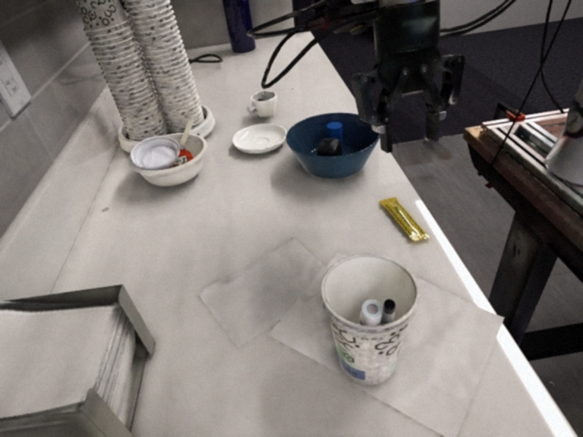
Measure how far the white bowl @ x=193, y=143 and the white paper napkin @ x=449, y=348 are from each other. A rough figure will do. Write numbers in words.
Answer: sixty-two centimetres
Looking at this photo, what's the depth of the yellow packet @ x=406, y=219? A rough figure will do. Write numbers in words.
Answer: sixty-one centimetres
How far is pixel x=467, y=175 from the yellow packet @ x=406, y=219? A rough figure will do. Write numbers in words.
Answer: one hundred seventy-three centimetres
